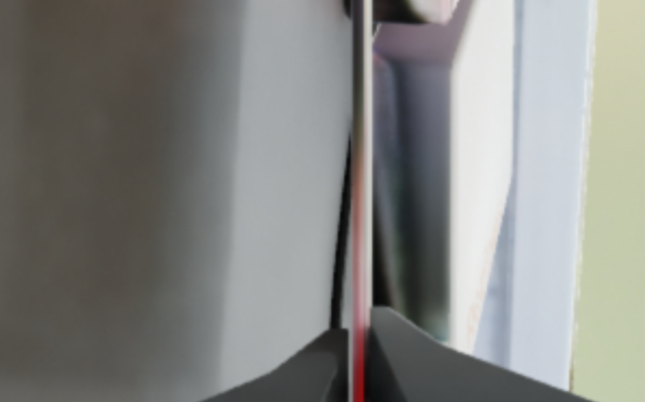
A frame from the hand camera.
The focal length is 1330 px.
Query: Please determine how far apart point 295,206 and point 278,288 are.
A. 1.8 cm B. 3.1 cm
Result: B
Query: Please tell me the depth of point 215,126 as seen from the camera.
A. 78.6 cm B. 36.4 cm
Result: B
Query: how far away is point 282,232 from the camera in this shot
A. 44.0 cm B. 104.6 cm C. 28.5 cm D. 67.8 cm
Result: A
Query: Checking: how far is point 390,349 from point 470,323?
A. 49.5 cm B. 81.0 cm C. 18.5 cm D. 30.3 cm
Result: A
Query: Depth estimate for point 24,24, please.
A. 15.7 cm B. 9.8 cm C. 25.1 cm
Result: C
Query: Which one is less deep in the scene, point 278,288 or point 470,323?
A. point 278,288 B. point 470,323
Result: A
